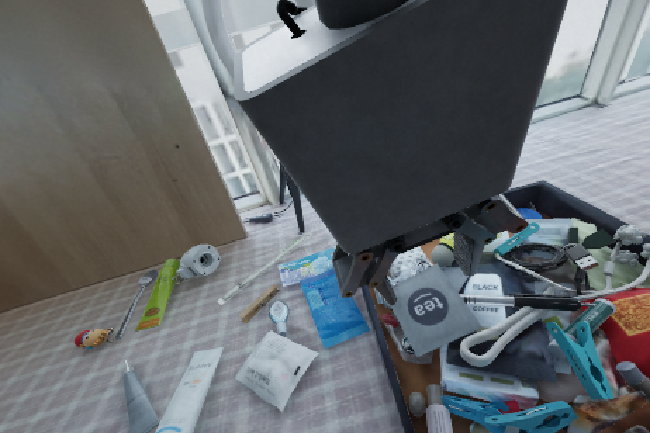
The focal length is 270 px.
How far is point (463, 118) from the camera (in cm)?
9.3
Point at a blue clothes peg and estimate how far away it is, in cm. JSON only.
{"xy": [587, 359], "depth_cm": 19.8}
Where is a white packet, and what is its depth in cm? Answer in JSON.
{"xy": [263, 369], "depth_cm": 29.9}
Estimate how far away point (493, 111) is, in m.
0.094
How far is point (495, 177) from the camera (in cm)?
12.3
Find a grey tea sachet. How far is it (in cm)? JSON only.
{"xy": [418, 315], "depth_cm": 26.8}
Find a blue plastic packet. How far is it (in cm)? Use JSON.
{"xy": [334, 331], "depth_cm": 34.3}
